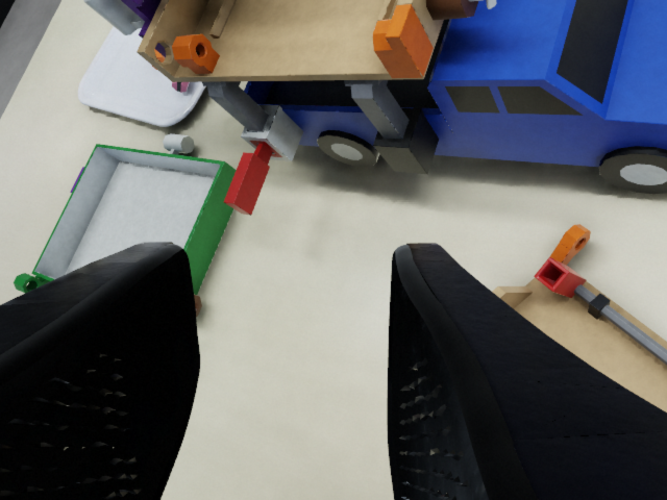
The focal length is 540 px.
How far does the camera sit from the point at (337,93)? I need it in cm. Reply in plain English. Close to 35.4cm.
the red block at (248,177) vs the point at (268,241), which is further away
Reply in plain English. The point at (268,241) lies farther out.
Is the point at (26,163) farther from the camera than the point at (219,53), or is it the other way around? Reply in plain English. The point at (26,163), it's more distant.
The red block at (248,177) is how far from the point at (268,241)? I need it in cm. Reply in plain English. Looks like 7.1cm.
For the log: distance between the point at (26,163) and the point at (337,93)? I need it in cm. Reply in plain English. 43.3cm
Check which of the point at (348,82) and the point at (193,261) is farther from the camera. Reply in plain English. I'd go with the point at (193,261).
